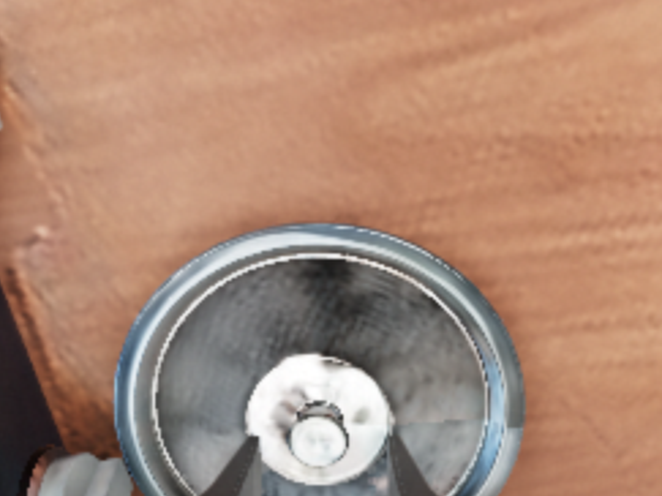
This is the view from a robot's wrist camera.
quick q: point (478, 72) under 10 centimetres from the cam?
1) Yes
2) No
2
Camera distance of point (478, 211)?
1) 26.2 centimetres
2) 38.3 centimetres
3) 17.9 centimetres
3
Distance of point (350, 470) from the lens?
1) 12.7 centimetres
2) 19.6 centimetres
2
